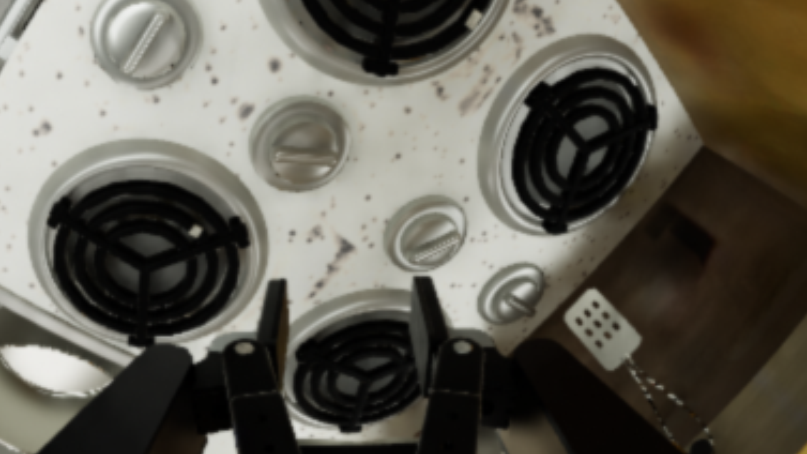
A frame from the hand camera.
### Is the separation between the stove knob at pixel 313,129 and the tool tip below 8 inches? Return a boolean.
True

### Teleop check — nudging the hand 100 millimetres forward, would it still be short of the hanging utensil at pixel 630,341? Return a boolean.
False

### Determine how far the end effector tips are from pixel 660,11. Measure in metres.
About 0.217 metres

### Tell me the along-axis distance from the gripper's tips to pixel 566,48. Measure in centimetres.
About 13.1 centimetres

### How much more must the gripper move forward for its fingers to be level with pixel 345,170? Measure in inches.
About 4.7 inches

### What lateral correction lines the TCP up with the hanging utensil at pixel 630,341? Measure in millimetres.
Right: 160 millimetres

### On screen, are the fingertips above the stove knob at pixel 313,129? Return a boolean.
False

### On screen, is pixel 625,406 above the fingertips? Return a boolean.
False

